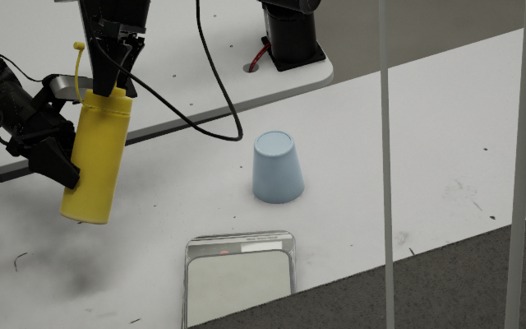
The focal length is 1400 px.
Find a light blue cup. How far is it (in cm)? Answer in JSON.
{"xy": [275, 177], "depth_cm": 192.5}
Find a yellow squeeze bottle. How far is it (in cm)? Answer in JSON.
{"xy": [96, 127], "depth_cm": 176.0}
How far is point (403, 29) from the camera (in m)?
3.508
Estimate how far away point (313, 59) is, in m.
2.194
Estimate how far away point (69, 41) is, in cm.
229.4
